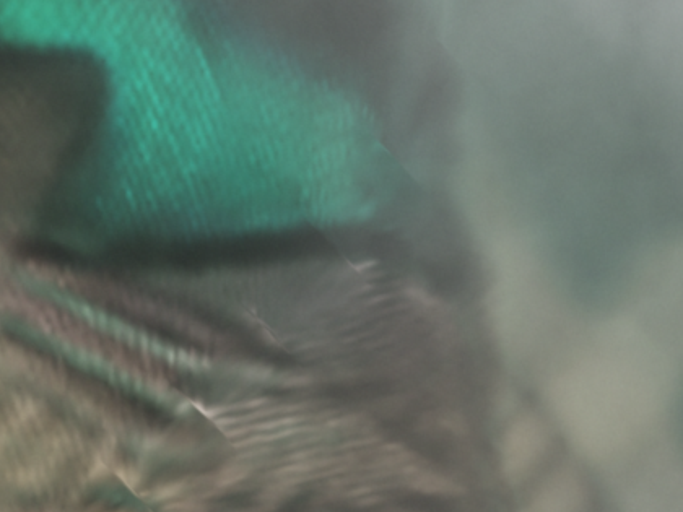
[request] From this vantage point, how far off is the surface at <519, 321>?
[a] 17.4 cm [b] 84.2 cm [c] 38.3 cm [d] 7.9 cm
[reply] [a] 17.4 cm
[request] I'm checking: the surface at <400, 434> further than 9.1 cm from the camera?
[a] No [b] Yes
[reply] [b] Yes
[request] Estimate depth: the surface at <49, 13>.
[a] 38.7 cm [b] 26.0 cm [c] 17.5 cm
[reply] [c] 17.5 cm
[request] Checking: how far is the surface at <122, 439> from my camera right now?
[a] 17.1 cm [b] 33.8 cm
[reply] [a] 17.1 cm
